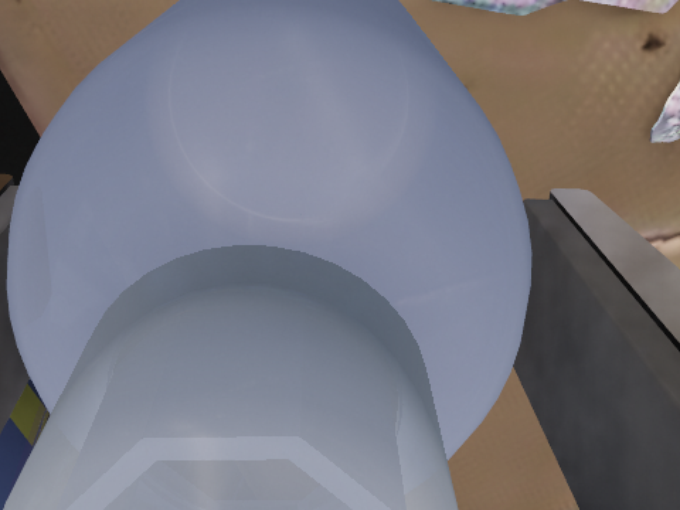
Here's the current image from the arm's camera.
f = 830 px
farther of the point at (649, 224) and the point at (573, 410): The point at (649, 224).
depth at the point at (523, 131): 191 mm.
far object the point at (588, 254) vs the point at (3, 105): The point at (3, 105).
the point at (669, 303) / the point at (573, 410) distance: 13 mm.
the point at (463, 65) z-depth: 186 mm.
estimated depth of the point at (669, 303): 65 mm.
